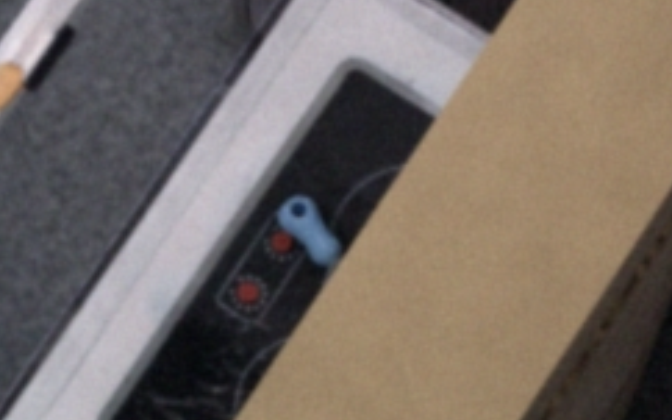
Question: Would you say the point at x=381, y=40 lies more than 300 cm from where the camera is?
[1] No
[2] Yes
Answer: 1

Question: Is the point at x=245, y=101 more distant from the camera than 90 cm?
[1] No
[2] Yes
Answer: 2

Question: What distance is the point at x=567, y=198 from the camera at?
[1] 368 cm
[2] 85 cm
[3] 41 cm
[4] 177 cm
Answer: 4

Question: What's the depth of the point at x=323, y=201 in this frame?
[1] 73 cm
[2] 221 cm
[3] 127 cm
Answer: 2

Question: Find the distance between the point at x=442, y=237 and the camera.
[1] 27 cm
[2] 94 cm
[3] 176 cm
[4] 50 cm
Answer: 3

